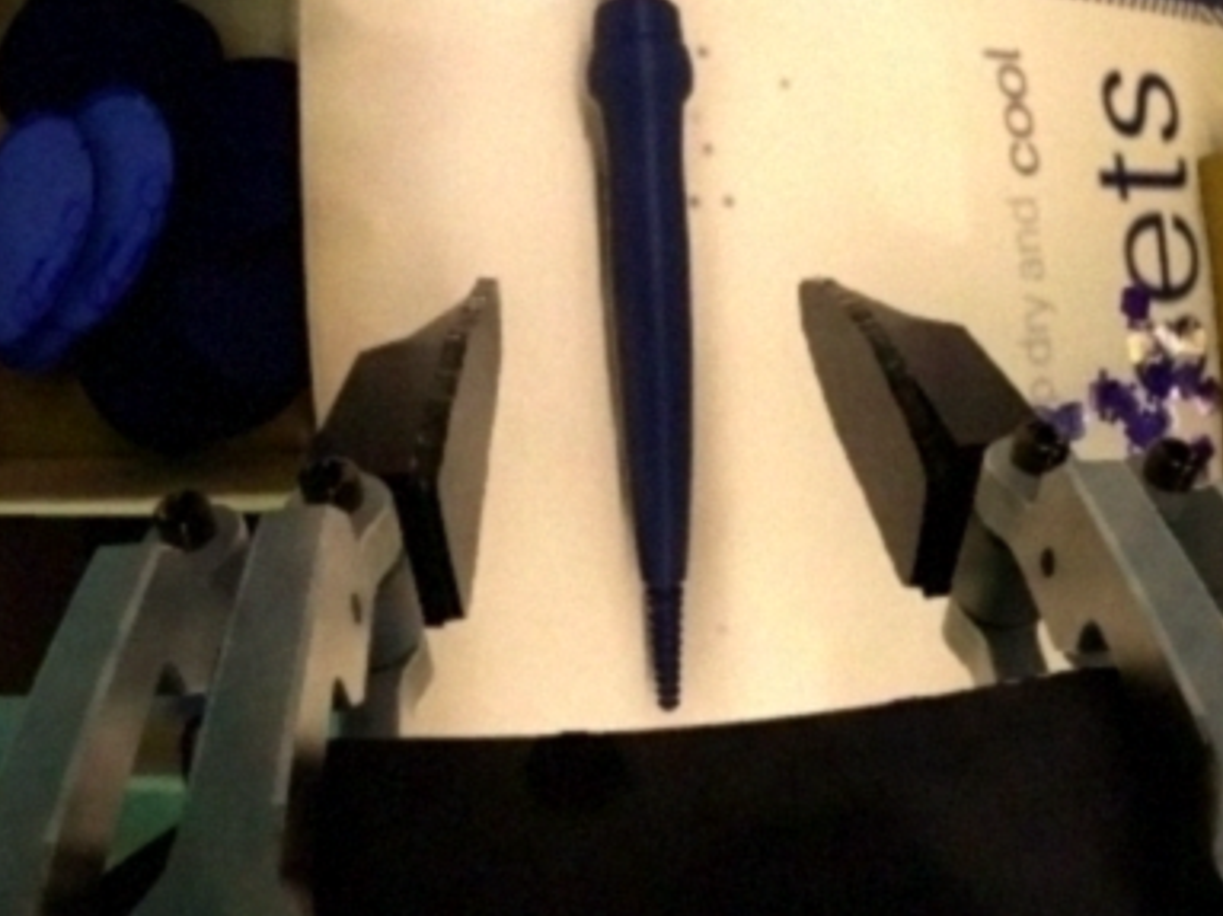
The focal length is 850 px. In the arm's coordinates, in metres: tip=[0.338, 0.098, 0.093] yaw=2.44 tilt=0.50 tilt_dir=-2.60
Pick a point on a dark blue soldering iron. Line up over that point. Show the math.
Dark blue soldering iron: pixel (633, 84)
Where the gripper would land: (602, 311)
Error right in the image: about 0.004 m
Error up in the image: about 0.043 m
Image right, in the arm's axes = (cos(yaw), sin(yaw)) = (cos(2.44), sin(2.44)) = (-0.764, 0.645)
Image up, in the arm's axes = (-sin(yaw), cos(yaw)) = (-0.645, -0.764)
Move = error right * image right + error up * image up = 0.004 * (-0.764, 0.645) + 0.043 * (-0.645, -0.764) = (-0.031, -0.030) m
New position = tip + move = (0.338, 0.098) + (-0.031, -0.030) = (0.307, 0.068) m
Distance to move = sqrt((-0.031)^2 + (-0.030)^2) = 0.043 m
Lined up already (within 0.02 m)? 0.043 >= 0.02, so no
